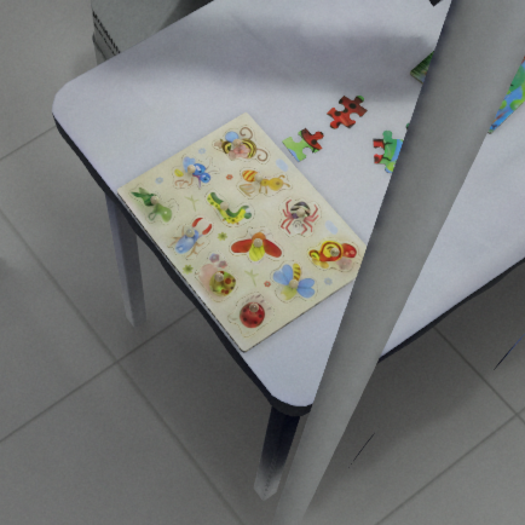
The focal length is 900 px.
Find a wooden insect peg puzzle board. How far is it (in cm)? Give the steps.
Pixel: (267, 208)
Opposite edges: (182, 277), (306, 178)
Span in the image = √((306 - 182)² + (277 - 178)²) = 159 px
Physical span ≈ 22.6 cm
Depth = focal length × physical span / span in the image = 900 × 22.6 / 159 = 127.9 cm
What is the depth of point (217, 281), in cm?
118.2
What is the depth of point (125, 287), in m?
1.823
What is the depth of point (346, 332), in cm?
38.9
